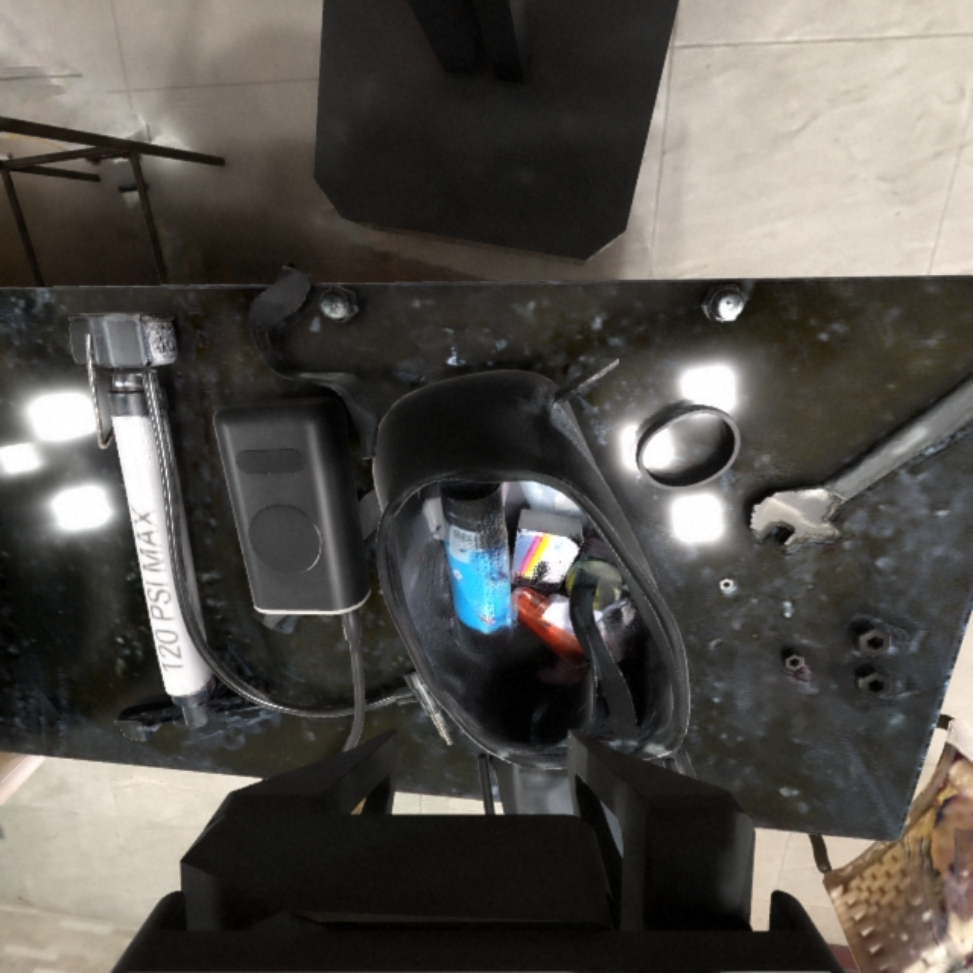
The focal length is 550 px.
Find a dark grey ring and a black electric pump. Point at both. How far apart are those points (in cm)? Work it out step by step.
Dark grey ring: at (698, 478), depth ≈ 33.5 cm
Black electric pump: at (277, 497), depth ≈ 33.7 cm
Offset across the image ≈ 25.7 cm
Depth offset = 33.7 − 33.5 = 0.2 cm
Straight-line distance = √(offset across the image² + depth offset²) = √(25.7² + 0.2²) = 25.7 cm
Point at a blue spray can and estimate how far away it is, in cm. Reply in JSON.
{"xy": [465, 517], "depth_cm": 27.7}
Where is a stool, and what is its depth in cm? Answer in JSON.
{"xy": [38, 131], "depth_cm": 87.5}
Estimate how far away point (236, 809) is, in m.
0.10
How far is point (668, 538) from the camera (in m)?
0.36
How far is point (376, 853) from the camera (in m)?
0.09
